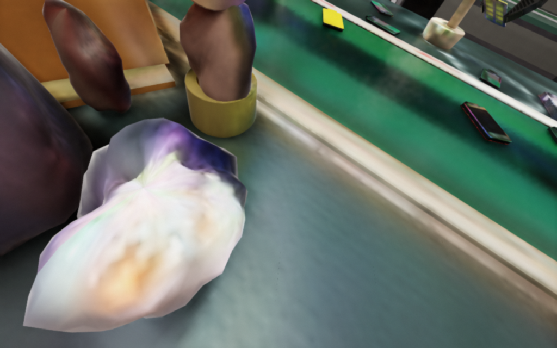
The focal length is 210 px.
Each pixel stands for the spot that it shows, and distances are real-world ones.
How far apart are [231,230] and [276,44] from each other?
0.376m

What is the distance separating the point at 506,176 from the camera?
0.307 metres

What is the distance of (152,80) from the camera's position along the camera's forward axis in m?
0.243

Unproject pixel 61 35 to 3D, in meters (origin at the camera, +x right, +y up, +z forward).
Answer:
(-0.159, 0.101, 0.150)

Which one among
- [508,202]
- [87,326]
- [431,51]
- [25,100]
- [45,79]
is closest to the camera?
[87,326]

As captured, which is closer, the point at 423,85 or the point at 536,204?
the point at 536,204

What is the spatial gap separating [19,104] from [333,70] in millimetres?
380

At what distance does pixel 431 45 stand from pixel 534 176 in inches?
18.07

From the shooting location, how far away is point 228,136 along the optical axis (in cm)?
23.0

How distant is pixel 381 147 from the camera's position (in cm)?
27.9

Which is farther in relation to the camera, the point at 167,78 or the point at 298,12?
the point at 298,12

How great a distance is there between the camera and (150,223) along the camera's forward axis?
84 millimetres

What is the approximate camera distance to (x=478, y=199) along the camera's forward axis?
265 millimetres

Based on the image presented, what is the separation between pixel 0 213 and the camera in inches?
4.08

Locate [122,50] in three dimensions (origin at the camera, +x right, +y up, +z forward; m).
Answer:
(-0.174, 0.138, 0.229)

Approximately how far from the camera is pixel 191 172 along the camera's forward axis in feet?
0.360

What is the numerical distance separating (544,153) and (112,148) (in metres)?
0.635

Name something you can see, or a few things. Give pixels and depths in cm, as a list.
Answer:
- white rail (396, 42): 51.6 cm
- white purple bag (122, 232): 7.8 cm
- cream desk fan (452, 32): 56.0 cm
